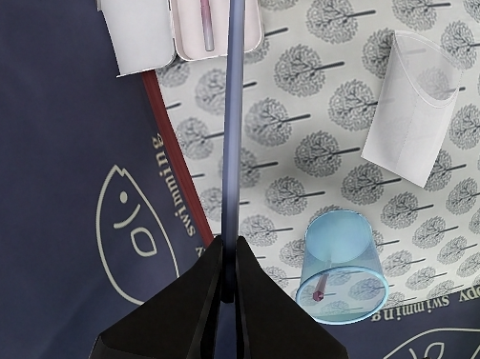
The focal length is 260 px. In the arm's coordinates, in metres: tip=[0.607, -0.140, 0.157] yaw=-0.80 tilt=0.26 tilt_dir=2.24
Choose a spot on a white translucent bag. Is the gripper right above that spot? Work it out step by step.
White translucent bag: pixel (417, 72)
Where the gripper would land: (277, 138)
Error right in the image ≈ 0.137 m
Error up in the image ≈ 0.086 m
Image right, in the arm's axes = (cos(yaw), sin(yaw)) = (cos(-0.80), sin(-0.80)) = (0.697, -0.717)
Image up, in the arm's axes = (-sin(yaw), cos(yaw)) = (0.717, 0.697)
Move = error right × image right + error up × image up = 0.137 × (0.697, -0.717) + 0.086 × (0.717, 0.697) = (0.157, -0.038) m
Target = tip + move = (0.607, -0.140) + (0.157, -0.038) = (0.764, -0.178) m
Distance to move = √(0.157² + (-0.038)²) = 0.162 m
Lined up (within 0.02 m)? 0.162 ≥ 0.02, so no
